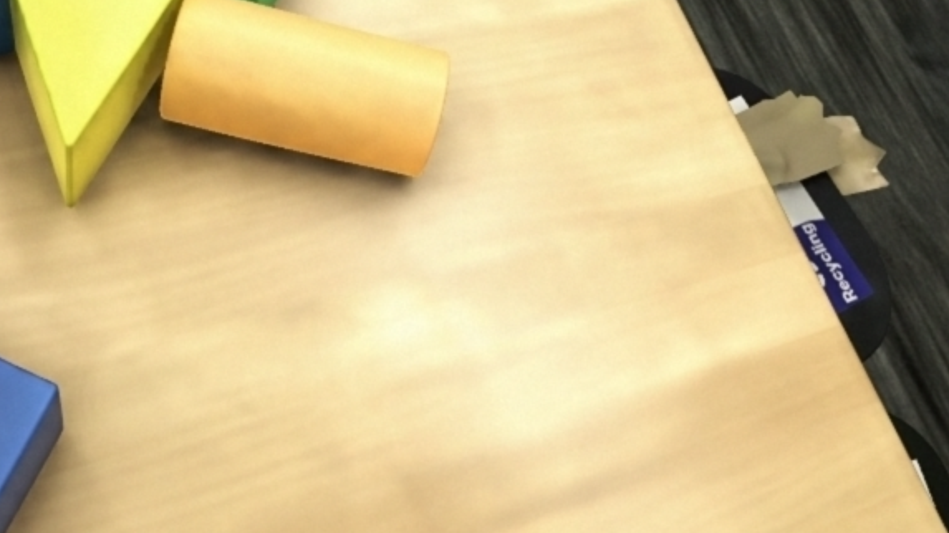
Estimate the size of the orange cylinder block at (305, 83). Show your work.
Actual size ≈ 7.5 cm
Opposite edges: (169, 50), (440, 117)
Size in the image = √((440 − 169)² + (117 − 50)²) = 279 px
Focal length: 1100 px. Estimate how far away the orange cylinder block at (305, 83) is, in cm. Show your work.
Depth = focal length × actual size ÷ size in the image = 1100 × 7.5 ÷ 279 = 29.6 cm
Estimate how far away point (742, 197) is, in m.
0.370
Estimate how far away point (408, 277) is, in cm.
32.0
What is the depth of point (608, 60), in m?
0.381
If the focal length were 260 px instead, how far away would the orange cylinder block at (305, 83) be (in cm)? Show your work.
Depth = focal length × actual size ÷ size in the image = 260 × 7.5 ÷ 279 = 7.0 cm
